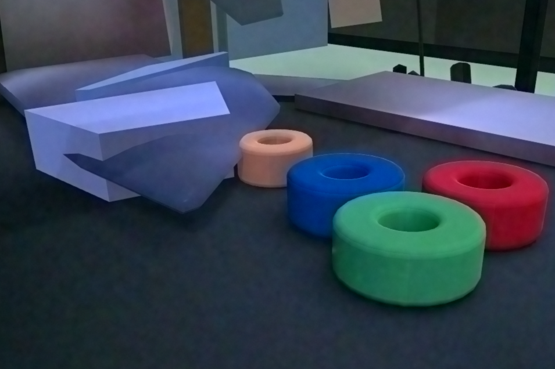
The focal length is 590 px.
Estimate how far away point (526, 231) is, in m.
0.160
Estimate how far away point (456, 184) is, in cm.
16.7
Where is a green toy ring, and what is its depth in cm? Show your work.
Position in the image: (441, 259)
Edges: (332, 247), (484, 250)
Size in the image = sqrt((484 - 332)^2 + (250 - 247)^2) = 152 px
True size ≈ 3.6 cm
Depth = focal length * true size / size in the image = 590 * 3.6 / 152 = 14.0 cm
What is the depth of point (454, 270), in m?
0.134
